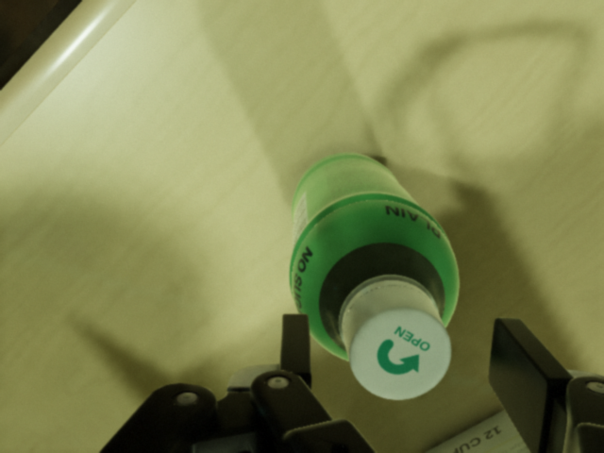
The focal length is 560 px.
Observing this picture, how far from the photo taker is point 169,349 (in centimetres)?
38.8

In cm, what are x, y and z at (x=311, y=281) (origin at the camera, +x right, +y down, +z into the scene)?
(0.4, 2.0, 20.1)

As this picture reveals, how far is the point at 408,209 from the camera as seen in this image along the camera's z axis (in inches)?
8.23

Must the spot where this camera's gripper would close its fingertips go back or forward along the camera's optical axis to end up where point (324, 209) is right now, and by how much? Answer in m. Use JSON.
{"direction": "forward", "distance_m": 0.052}

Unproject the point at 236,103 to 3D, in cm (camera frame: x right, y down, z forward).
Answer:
(-4.0, -7.6, 34.7)

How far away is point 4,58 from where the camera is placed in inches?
42.22

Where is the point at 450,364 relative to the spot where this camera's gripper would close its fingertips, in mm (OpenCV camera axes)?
(75, 62, 223)

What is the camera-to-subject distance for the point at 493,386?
0.162 metres

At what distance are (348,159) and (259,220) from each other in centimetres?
8.1

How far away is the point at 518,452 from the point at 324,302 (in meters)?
0.237

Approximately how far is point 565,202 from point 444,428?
7.06 inches

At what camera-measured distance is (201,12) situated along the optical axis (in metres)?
0.334

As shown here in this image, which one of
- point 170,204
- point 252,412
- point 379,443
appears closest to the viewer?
point 252,412

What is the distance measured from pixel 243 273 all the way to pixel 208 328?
0.047 meters

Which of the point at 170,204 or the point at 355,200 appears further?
the point at 170,204

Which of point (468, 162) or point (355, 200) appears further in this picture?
point (468, 162)

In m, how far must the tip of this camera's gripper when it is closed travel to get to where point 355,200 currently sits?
0.066

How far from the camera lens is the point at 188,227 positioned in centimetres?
36.7

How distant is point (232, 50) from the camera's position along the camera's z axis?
0.339 meters

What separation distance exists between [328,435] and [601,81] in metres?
0.331

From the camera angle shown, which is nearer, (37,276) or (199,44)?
(199,44)

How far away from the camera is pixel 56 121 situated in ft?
1.146

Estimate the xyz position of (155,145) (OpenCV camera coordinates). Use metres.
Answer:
(-0.092, -0.051, 0.353)

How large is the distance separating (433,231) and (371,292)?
1.81 inches

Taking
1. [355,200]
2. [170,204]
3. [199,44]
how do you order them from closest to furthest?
[355,200] < [199,44] < [170,204]

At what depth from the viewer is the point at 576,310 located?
38.2cm

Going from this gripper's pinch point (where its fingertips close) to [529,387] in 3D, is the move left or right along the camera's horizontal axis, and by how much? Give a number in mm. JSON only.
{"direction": "right", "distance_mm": 27}
